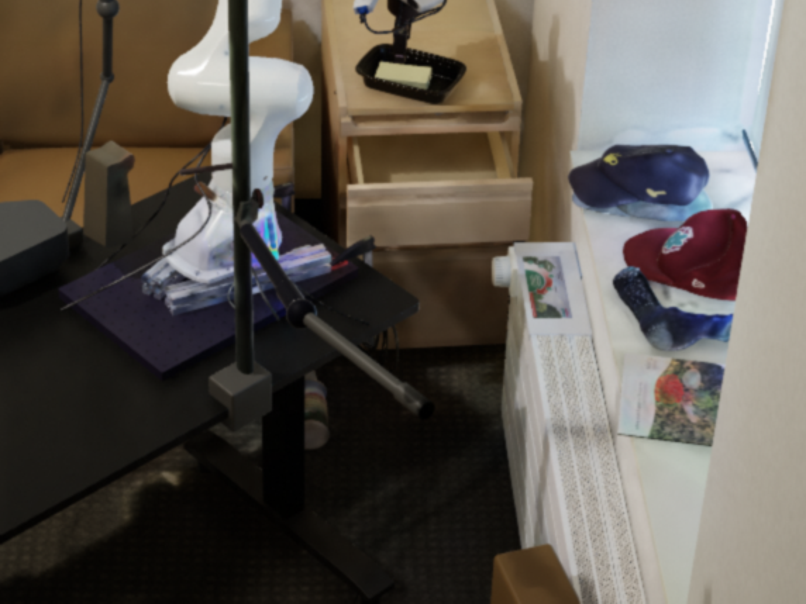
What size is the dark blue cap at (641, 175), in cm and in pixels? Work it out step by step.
True size ≈ 27.3 cm
Edge pixels: (568, 178), (708, 173)
Size in the image = √((708 - 568)² + (178 - 173)²) = 140 px
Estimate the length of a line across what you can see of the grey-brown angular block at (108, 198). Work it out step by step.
True size ≈ 19.3 cm
Edge pixels: (108, 247), (110, 140)
Size in the image = √((110 - 108)² + (247 - 140)²) = 107 px
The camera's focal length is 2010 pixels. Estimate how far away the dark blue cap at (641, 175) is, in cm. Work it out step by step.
Distance from the camera = focal length · true size / size in the image = 2010 · 27.3 / 140 = 391.9 cm
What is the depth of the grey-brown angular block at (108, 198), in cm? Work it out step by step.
Distance from the camera = focal length · true size / size in the image = 2010 · 19.3 / 107 = 362.6 cm
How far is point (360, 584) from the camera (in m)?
4.033
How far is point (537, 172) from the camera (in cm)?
473.0
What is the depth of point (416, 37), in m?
4.548
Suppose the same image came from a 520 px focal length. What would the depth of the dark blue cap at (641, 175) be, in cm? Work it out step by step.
Distance from the camera = focal length · true size / size in the image = 520 · 27.3 / 140 = 101.4 cm
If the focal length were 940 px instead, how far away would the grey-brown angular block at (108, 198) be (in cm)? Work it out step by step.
Distance from the camera = focal length · true size / size in the image = 940 · 19.3 / 107 = 169.6 cm
